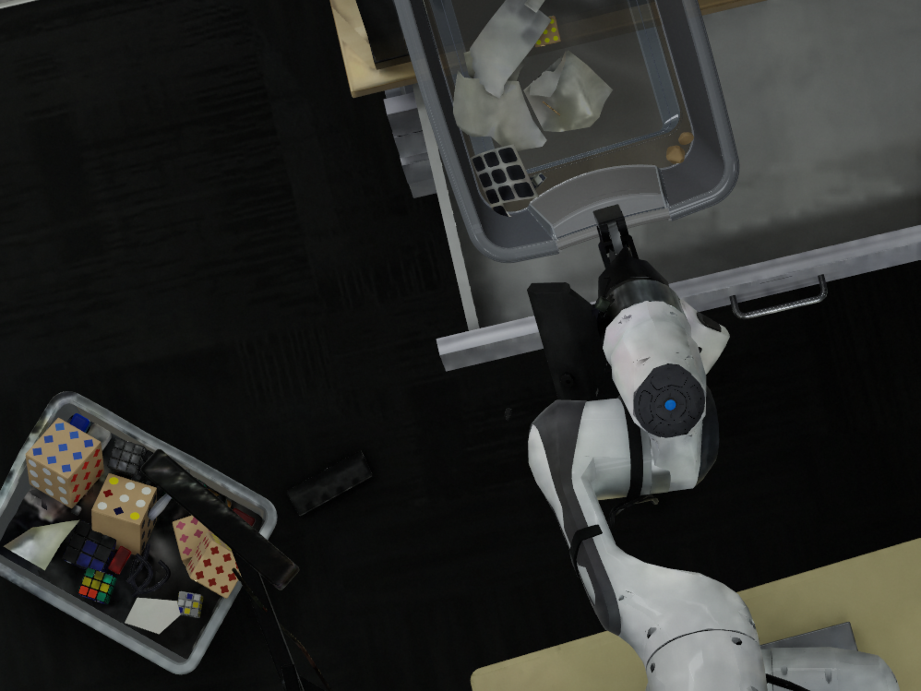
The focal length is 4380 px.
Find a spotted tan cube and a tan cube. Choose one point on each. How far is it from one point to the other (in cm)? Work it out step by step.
Spotted tan cube: pixel (120, 503), depth ≈ 549.9 cm
Tan cube: pixel (68, 463), depth ≈ 547.4 cm
Difference in the image plane ≈ 8.1 cm
Depth difference = 549.9 − 547.4 = 2.5 cm
Straight-line distance = √(difference in the image plane² + depth difference²) = √(8.1² + 2.5²) = 8.5 cm
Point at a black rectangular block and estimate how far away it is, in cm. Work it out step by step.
Position in the image: (339, 474)
Edges: (292, 503), (367, 462)
Size in pixels = √((367 − 292)² + (503 − 462)²) = 85 px
Real size ≈ 10.9 cm
Depth = focal length × real size ÷ size in pixels = 4380 × 10.9 ÷ 85 = 561.7 cm
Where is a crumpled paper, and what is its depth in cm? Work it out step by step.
Position in the image: (582, 89)
Edges: (540, 124), (594, 71)
Size in pixels = √((594 − 540)² + (124 − 71)²) = 76 px
Real size ≈ 8.2 cm
Depth = focal length × real size ÷ size in pixels = 4380 × 8.2 ÷ 76 = 472.6 cm
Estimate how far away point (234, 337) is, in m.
5.652
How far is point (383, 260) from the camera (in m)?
5.654
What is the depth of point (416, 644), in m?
5.570
